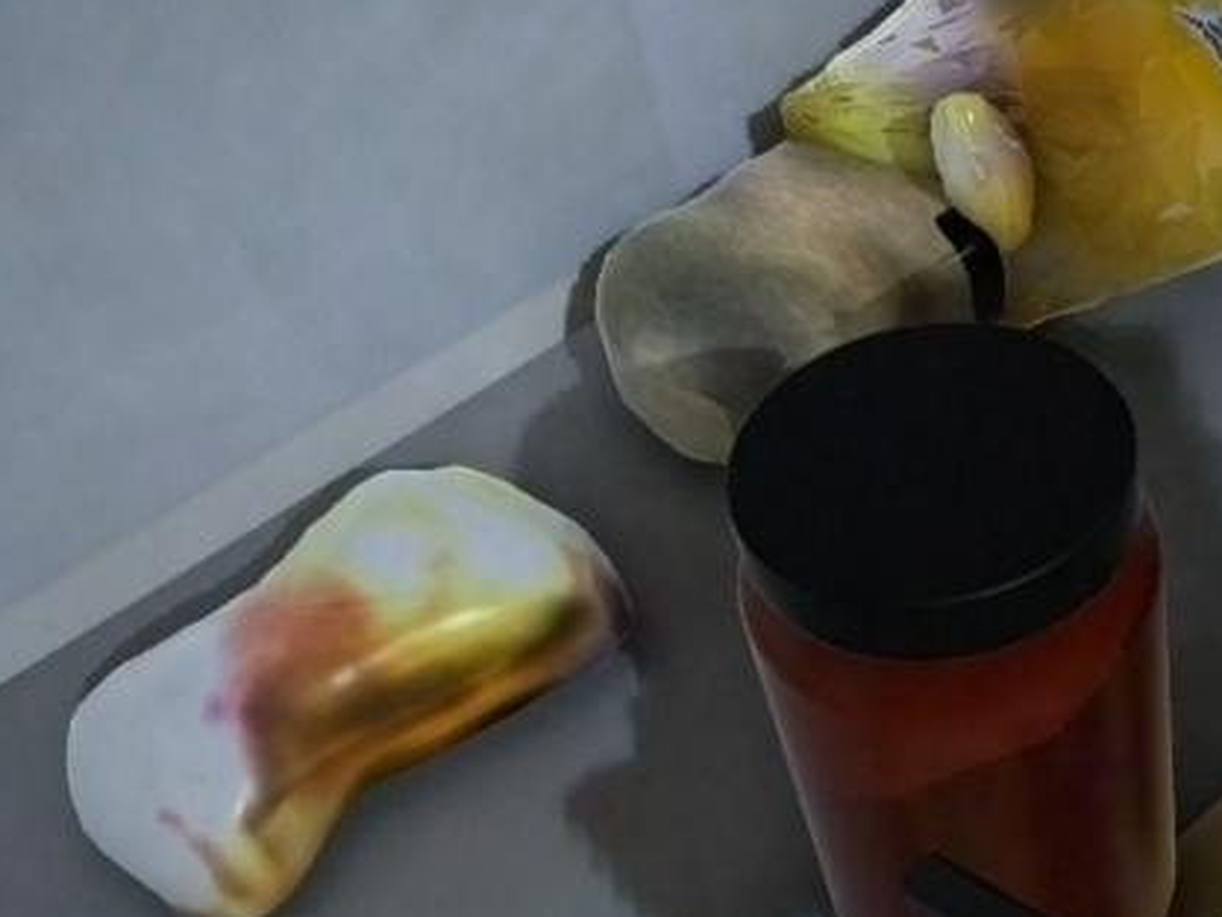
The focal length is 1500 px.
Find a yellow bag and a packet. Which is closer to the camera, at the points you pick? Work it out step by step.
Yellow bag: pixel (1006, 77), depth ≈ 40.1 cm
Packet: pixel (171, 748), depth ≈ 33.3 cm
Compare the depths: 33.3 < 40.1
Closer to the camera: packet
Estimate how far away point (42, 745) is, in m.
0.397
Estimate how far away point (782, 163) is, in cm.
44.4
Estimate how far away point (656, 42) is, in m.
0.457
